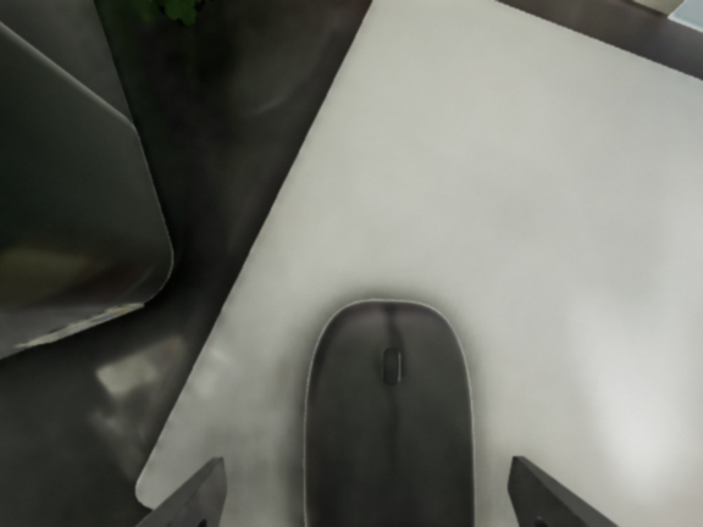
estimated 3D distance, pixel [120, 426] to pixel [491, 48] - 23.4 cm.
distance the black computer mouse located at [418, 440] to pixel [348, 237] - 7.6 cm.
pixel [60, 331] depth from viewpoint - 12.9 cm.
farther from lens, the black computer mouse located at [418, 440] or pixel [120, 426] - Pixel [120, 426].
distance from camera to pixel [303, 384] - 12.9 cm.
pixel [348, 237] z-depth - 13.4 cm.
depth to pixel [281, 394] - 12.9 cm.
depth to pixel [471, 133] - 13.7 cm.
